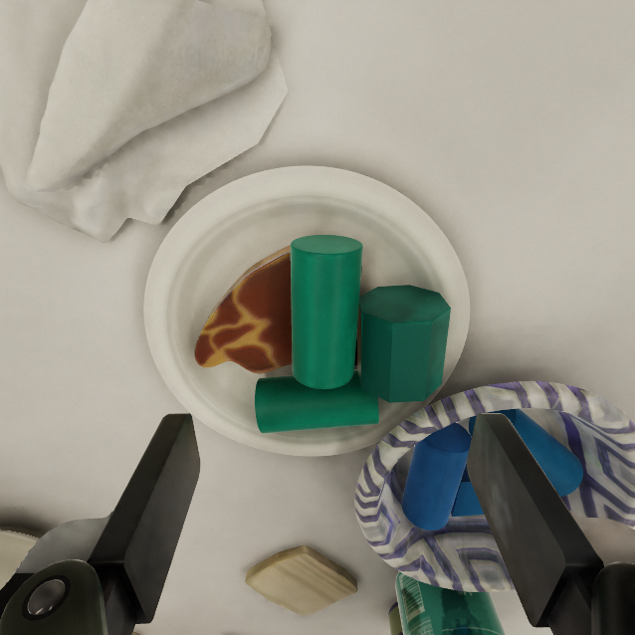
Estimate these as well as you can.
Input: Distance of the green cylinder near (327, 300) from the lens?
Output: Around 140 mm.
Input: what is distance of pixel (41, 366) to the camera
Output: Roughly 205 mm.
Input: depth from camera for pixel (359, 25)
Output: I'd estimate 137 mm.
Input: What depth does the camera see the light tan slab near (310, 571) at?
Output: Around 277 mm.
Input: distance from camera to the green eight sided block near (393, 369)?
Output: I'd estimate 155 mm.
